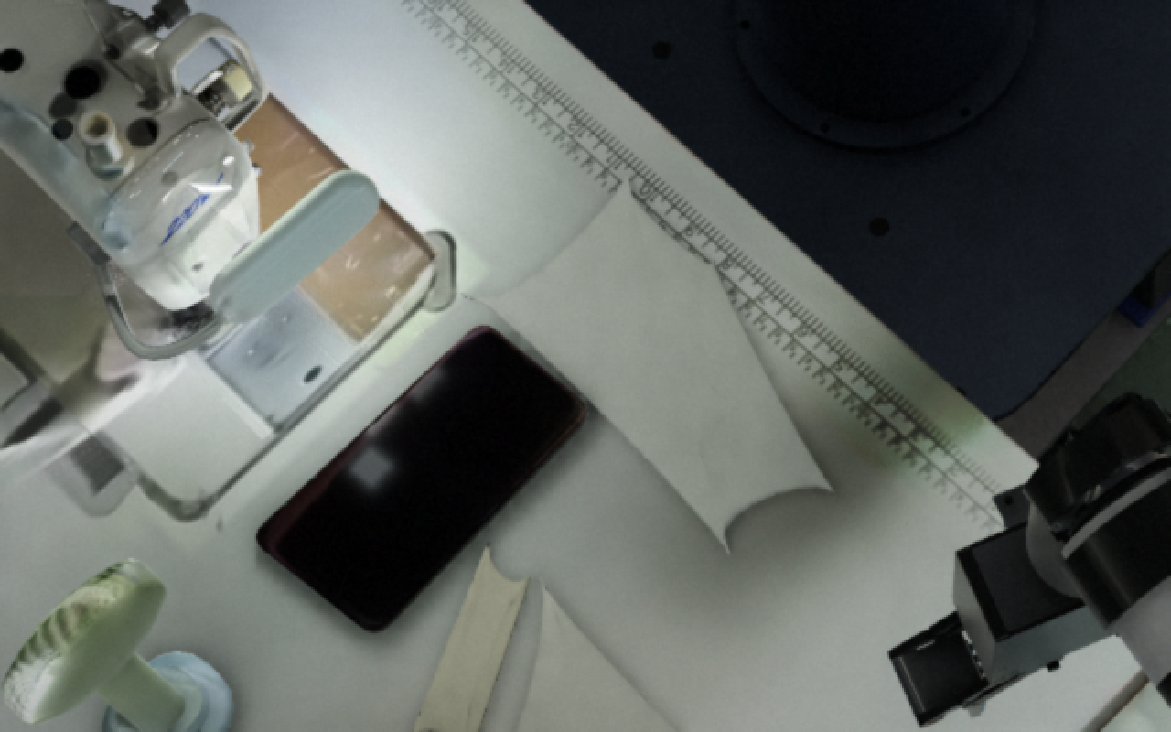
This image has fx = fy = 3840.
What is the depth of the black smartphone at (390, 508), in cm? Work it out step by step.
Actual span ~ 15.3 cm
Edge pixels: (312, 589), (534, 360)
Span in pixels = sqrt((534 - 312)**2 + (589 - 360)**2) = 319 px
Distance = focal length * actual span / span in pixels = 3840 * 15.3 / 319 = 184.2 cm
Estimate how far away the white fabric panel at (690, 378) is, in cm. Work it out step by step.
Actual span ~ 17.0 cm
Edge pixels: (561, 252), (802, 488)
Span in pixels = sqrt((802 - 561)**2 + (488 - 252)**2) = 337 px
Distance = focal length * actual span / span in pixels = 3840 * 17.0 / 337 = 193.7 cm
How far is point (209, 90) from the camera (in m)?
1.795
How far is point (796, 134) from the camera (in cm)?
244.1
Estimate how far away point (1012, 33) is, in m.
2.433
